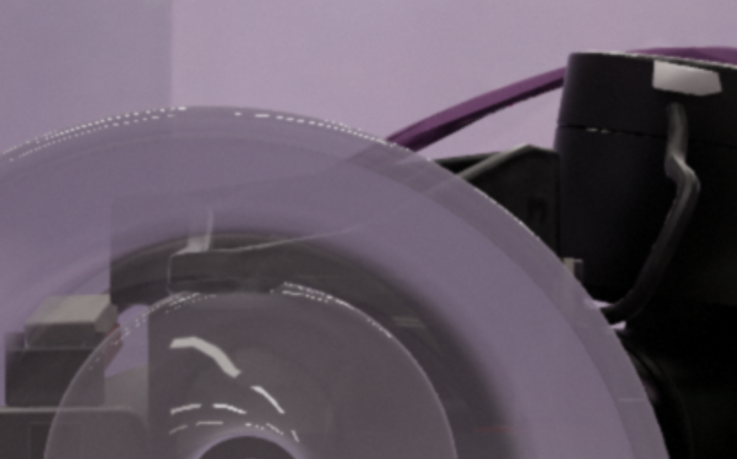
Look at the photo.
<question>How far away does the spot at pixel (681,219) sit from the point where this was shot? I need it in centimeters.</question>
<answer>about 33.4 centimeters</answer>
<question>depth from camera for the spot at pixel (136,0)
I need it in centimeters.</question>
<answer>about 99.3 centimeters</answer>
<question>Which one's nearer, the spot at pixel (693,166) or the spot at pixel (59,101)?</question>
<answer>the spot at pixel (693,166)</answer>
